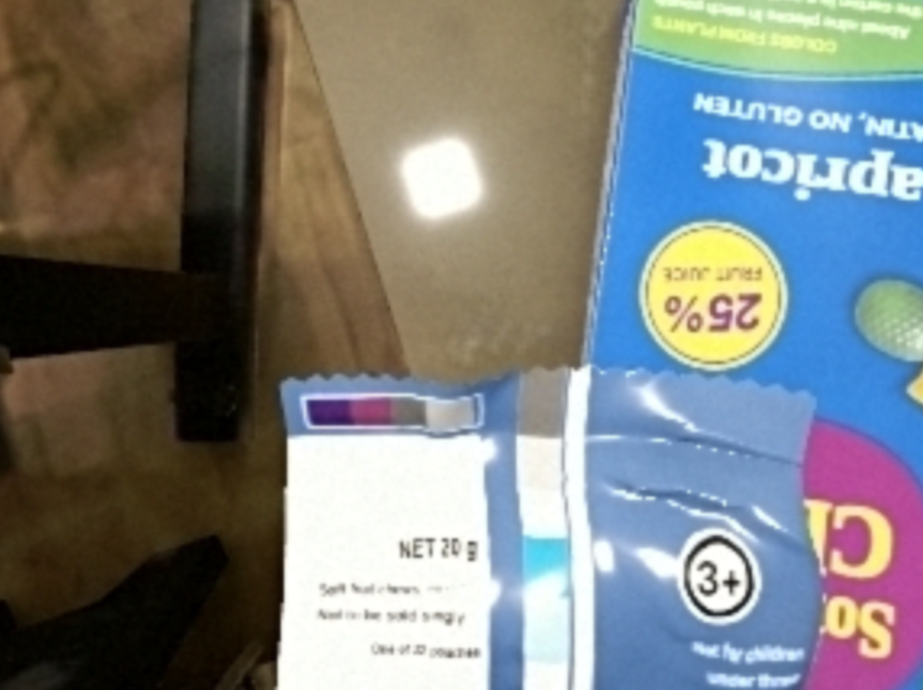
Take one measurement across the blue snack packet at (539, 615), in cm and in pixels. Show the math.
Actual size ≈ 6.6 cm
Edge pixels: (284, 615), (822, 615)
Size in pixels = 822 - 284 = 538 px
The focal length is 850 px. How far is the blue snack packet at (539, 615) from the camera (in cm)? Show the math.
Distance = focal length · actual size / size in pixels = 850 · 6.6 / 538 = 10.4 cm
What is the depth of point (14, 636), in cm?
100.1
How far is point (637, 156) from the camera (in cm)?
21.5
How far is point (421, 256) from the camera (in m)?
0.27
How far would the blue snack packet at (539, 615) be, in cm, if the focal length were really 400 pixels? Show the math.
Distance = focal length · actual size / size in pixels = 400 · 6.6 / 538 = 4.9 cm
